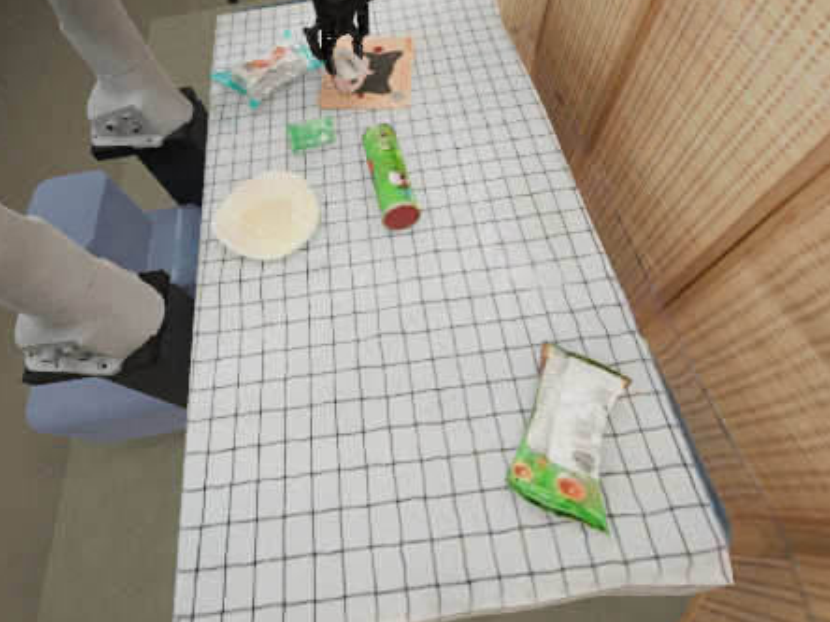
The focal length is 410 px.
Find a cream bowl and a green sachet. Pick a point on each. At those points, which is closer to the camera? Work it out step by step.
Cream bowl: at (262, 226), depth ≈ 77.4 cm
Green sachet: at (300, 133), depth ≈ 88.4 cm
Depths: 77.4 < 88.4
Answer: cream bowl
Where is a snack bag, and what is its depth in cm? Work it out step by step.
Pixel: (548, 458)
Edges: (554, 515), (596, 362)
Size in the image = √((596 - 554)² + (515 - 362)²) = 159 px
Actual size ≈ 21.2 cm
Distance from the camera = focal length × actual size / size in the image = 410 × 21.2 / 159 = 54.7 cm
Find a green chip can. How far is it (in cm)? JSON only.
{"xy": [387, 159], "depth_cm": 74.2}
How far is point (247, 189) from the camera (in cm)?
81.1
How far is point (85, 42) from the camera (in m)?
0.718
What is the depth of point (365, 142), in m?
0.789
